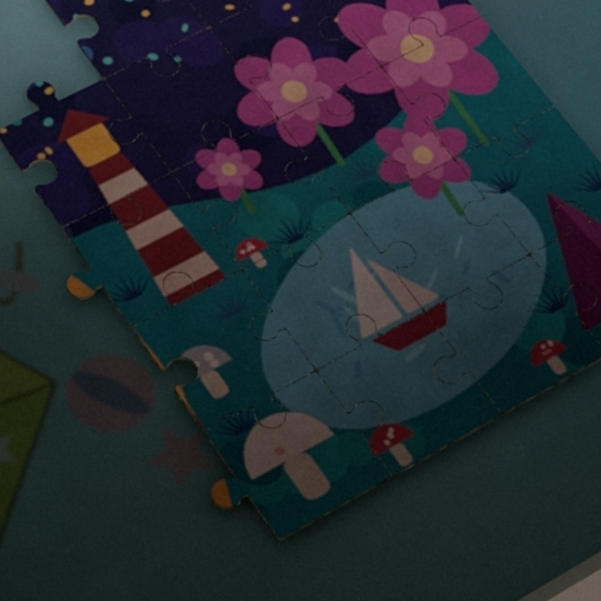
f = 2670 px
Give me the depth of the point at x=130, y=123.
Its depth is about 94 cm.
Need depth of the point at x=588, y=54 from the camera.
Around 98 cm.
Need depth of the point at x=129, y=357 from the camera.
I'd say 90 cm.
